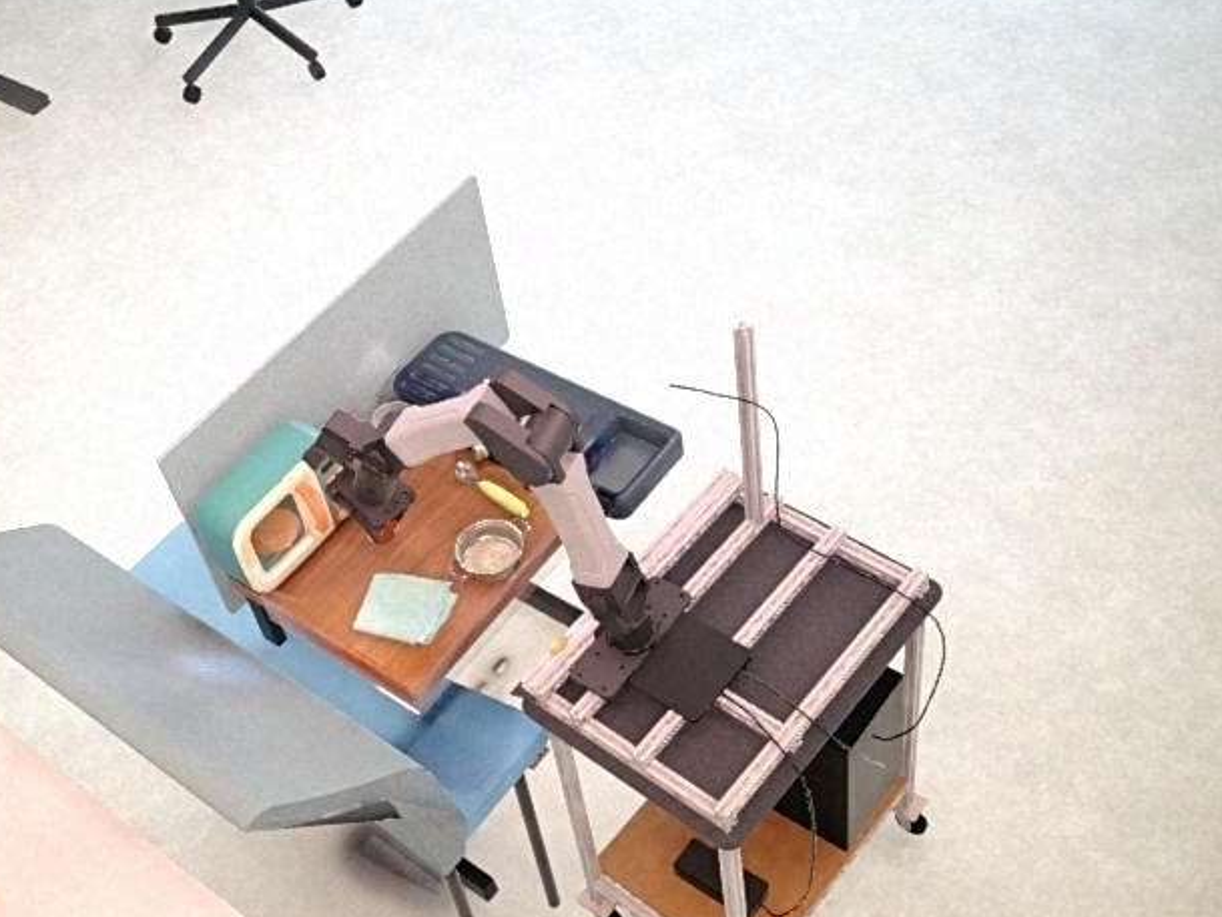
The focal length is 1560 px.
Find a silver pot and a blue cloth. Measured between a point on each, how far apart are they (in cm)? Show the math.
Silver pot: pixel (490, 540), depth ≈ 228.8 cm
Blue cloth: pixel (428, 608), depth ≈ 221.5 cm
Difference across the image ≈ 12.8 cm
Depth difference = 228.8 − 221.5 = 7.3 cm
Distance = √(difference across the image² + depth difference²) = √(12.8² + 7.3²) = 14.7 cm
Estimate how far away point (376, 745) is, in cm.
206.5
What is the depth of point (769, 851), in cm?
243.8
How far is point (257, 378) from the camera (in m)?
2.264
